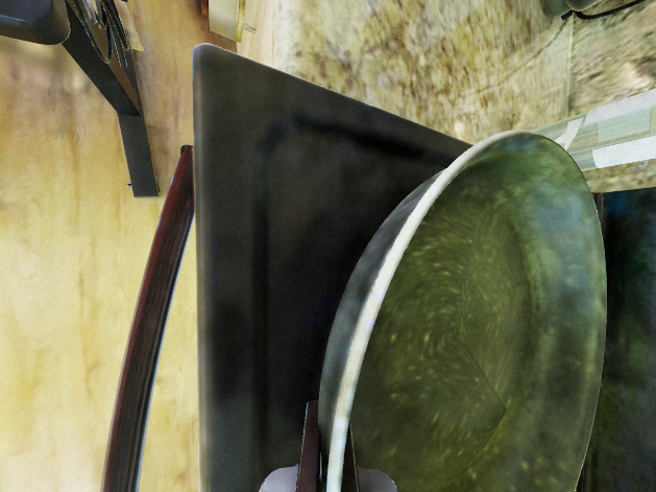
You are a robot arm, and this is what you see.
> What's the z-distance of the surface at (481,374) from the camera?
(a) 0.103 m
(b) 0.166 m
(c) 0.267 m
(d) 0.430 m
(b) 0.166 m
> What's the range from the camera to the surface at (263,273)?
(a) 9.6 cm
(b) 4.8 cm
(a) 9.6 cm
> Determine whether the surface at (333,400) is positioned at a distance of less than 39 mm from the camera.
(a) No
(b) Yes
(a) No
